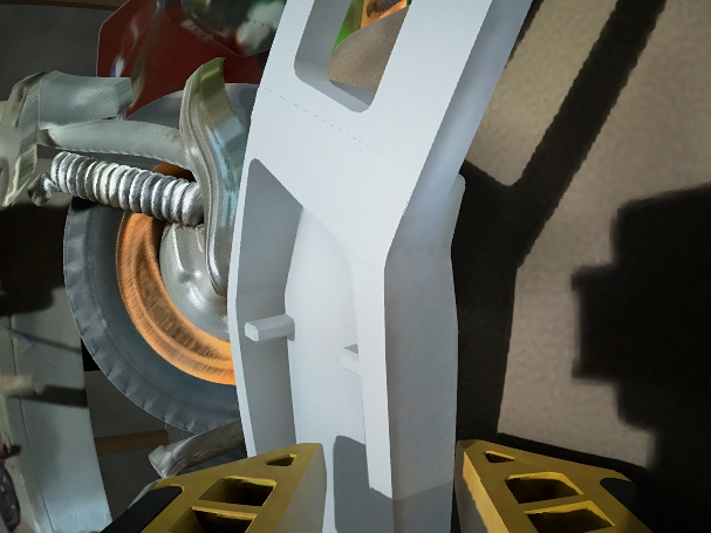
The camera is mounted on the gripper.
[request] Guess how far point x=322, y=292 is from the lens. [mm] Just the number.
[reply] 91
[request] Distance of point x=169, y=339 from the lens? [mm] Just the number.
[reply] 395
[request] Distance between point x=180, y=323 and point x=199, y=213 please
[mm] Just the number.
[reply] 133
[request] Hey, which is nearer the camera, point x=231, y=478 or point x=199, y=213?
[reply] point x=231, y=478
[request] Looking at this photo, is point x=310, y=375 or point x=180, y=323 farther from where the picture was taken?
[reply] point x=180, y=323
